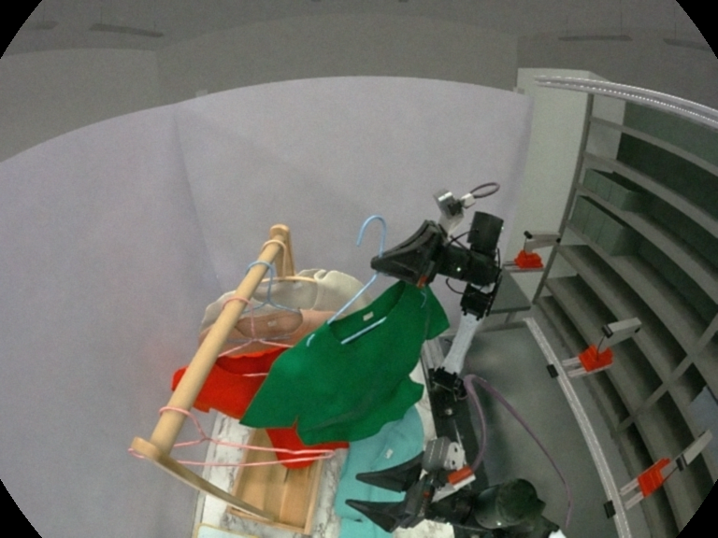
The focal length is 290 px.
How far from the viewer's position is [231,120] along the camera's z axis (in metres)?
0.664

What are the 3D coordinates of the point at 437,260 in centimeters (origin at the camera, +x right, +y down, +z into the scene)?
(12.4, -1.4, 43.8)

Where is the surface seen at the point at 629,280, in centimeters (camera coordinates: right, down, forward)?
(168.4, 7.3, 121.8)

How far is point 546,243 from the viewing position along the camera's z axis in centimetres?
143.4

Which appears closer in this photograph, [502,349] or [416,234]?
[416,234]

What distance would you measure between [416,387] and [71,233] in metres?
0.900

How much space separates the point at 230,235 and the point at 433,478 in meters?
0.872

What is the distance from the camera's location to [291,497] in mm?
605

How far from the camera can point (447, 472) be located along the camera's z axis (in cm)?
23.7

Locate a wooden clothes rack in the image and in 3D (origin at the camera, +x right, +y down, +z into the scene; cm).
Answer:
[266,503], at (-25.7, 65.5, 58.1)

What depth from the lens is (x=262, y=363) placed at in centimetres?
60.3

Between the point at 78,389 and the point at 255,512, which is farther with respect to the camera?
the point at 255,512

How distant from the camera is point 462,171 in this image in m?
0.786

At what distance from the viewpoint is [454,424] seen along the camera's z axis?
79.7 centimetres

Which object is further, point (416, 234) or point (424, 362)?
point (424, 362)

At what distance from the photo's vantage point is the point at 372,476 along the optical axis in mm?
332

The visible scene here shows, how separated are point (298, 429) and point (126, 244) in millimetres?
572

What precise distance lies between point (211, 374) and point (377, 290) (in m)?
0.647
